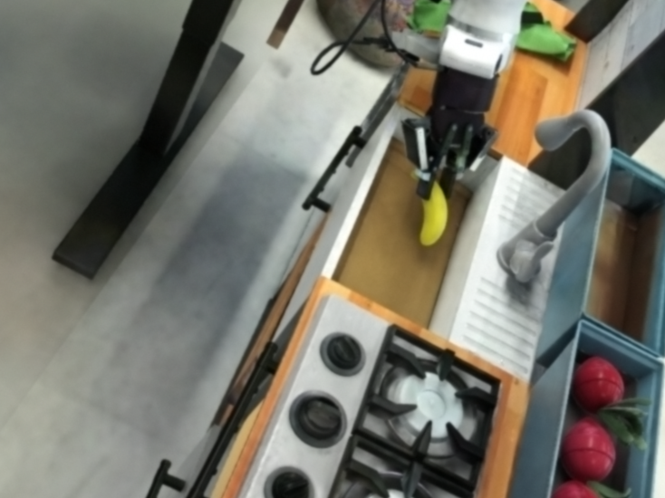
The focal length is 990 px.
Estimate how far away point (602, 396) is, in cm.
94.6
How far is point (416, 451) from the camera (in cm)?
96.3
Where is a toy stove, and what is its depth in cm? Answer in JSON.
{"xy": [390, 454], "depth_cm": 95.6}
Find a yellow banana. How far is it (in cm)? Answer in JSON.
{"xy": [429, 234], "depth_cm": 123.6}
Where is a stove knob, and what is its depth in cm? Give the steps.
Pixel: (293, 485)
Endpoints: (271, 491), (308, 491)
Apparent size = 308 − 271 = 37 px
Actual size ≈ 3.3 cm
Distance from the camera = focal length × actual size ÷ apparent size = 990 × 3.3 ÷ 37 = 88.3 cm
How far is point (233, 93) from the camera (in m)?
1.957
